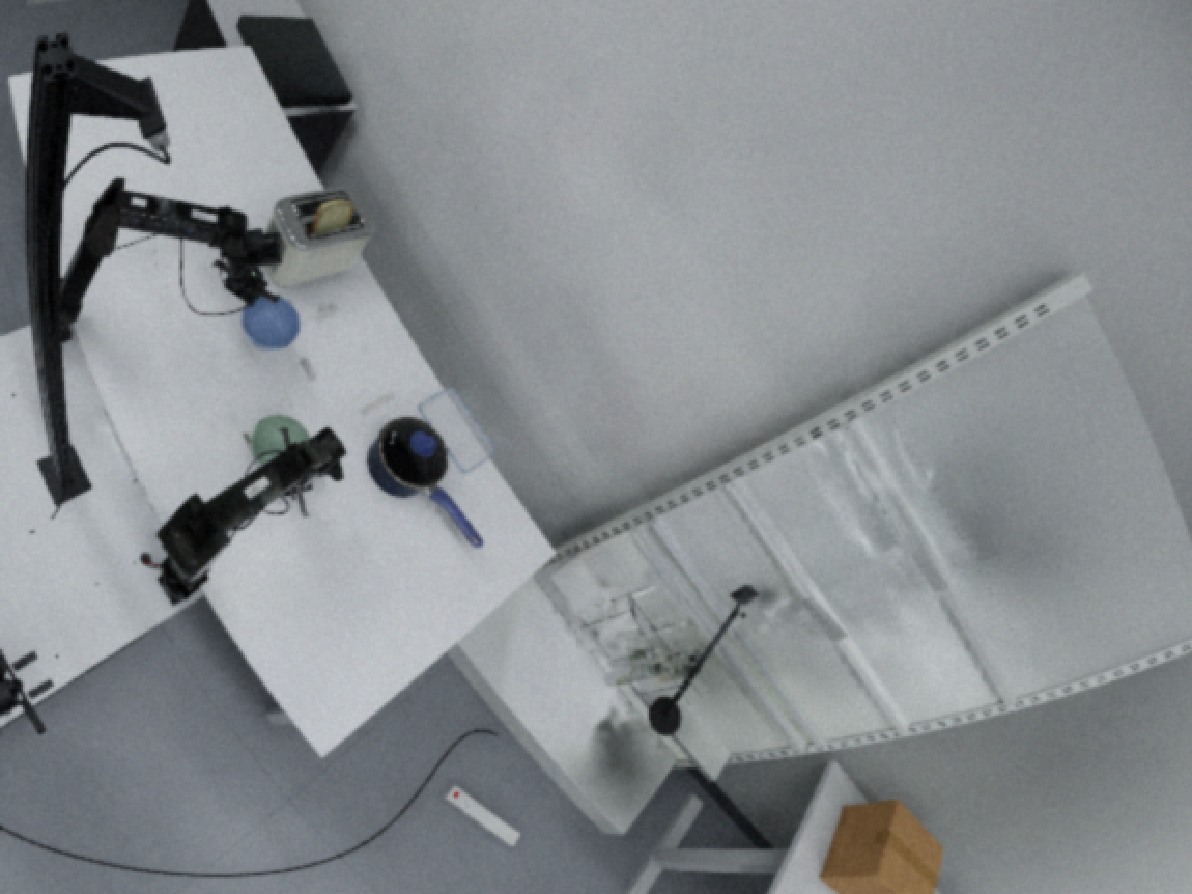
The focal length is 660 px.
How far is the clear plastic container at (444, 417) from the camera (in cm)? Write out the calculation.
True size ≈ 22.0 cm
Edges: (428, 390), (480, 465)
Apparent size = √((480 − 428)² + (465 − 390)²) = 91 px
Distance from the camera = focal length × true size ÷ apparent size = 660 × 22.0 ÷ 91 = 159.6 cm
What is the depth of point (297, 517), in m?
1.21
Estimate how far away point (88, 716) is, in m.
1.12
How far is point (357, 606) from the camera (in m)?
1.21
